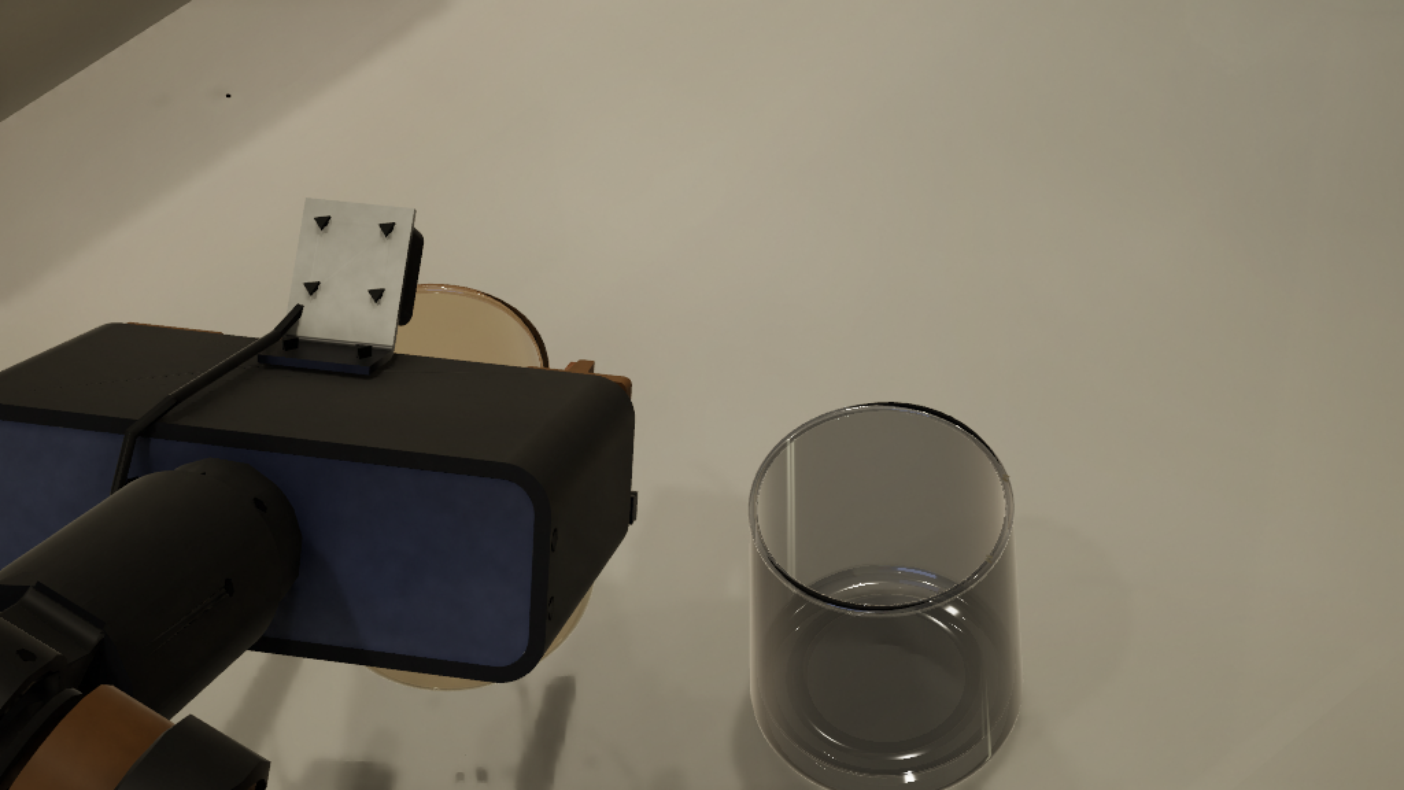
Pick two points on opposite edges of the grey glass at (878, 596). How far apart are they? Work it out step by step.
Physical size ≈ 7.2 cm
Edges: (750, 597), (1018, 595)
Size in the image = √((1018 - 750)² + (597 - 595)²) = 268 px
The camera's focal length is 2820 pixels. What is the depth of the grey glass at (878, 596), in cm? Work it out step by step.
Distance = focal length × physical size / size in the image = 2820 × 7.2 / 268 = 75.8 cm
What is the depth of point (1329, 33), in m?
0.98
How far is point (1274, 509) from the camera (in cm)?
84.6
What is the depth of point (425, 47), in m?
1.00
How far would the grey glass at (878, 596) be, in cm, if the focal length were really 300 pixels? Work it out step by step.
Distance = focal length × physical size / size in the image = 300 × 7.2 / 268 = 8.1 cm
